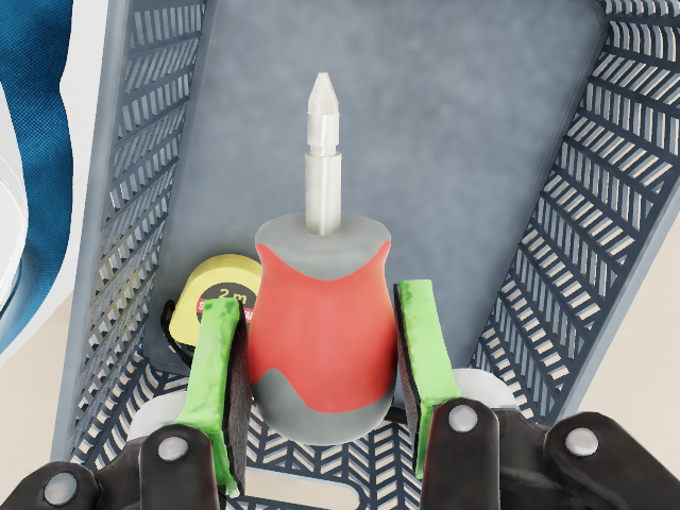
Input: I'm trying to tell which is farther from the camera, the point at <347, 175> or the stubby screwdriver @ <340, 367>.
Output: The point at <347, 175>.
Input: Distance from camera: which is greater, the point at <159, 257> or the point at <108, 117>?
Output: The point at <159, 257>.
Input: Estimate the distance from the camera to the point at <332, 36>.
Output: 33.5 centimetres.
Input: I need the actual distance from the stubby screwdriver @ <340, 367> to the point at <159, 257>, not the on-screen one.
Output: 27.2 centimetres.
